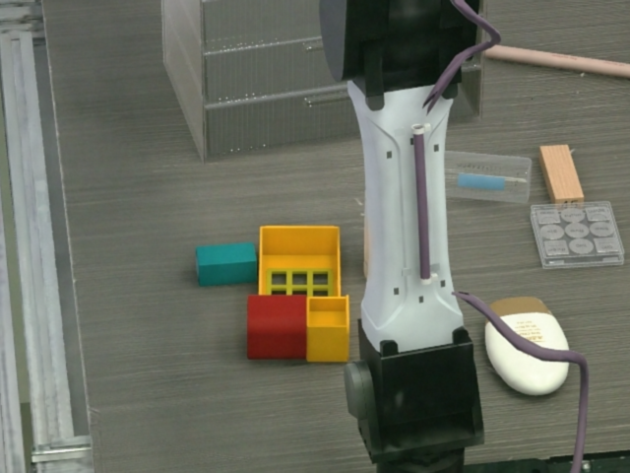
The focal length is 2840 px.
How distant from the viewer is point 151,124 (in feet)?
8.008

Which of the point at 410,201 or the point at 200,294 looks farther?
the point at 200,294

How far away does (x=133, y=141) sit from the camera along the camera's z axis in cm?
242.2

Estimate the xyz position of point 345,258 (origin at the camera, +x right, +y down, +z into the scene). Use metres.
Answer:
(0.024, 0.018, 2.295)

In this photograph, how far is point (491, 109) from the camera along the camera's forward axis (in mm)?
2461

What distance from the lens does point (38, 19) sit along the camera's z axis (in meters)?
2.612

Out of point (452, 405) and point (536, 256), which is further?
point (536, 256)

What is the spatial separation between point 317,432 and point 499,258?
0.257 m

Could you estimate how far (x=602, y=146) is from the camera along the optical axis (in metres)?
2.419

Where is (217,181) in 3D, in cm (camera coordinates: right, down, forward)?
(-8.2, -4.6, 237.7)

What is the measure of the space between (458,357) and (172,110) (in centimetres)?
57.8

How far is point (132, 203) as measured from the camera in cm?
235.2

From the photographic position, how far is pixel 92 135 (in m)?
2.428

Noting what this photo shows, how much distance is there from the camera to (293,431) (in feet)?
6.989

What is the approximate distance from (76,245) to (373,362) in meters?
0.418

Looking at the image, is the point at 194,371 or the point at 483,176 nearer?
the point at 194,371

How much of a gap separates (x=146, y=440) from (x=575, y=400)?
0.328 m

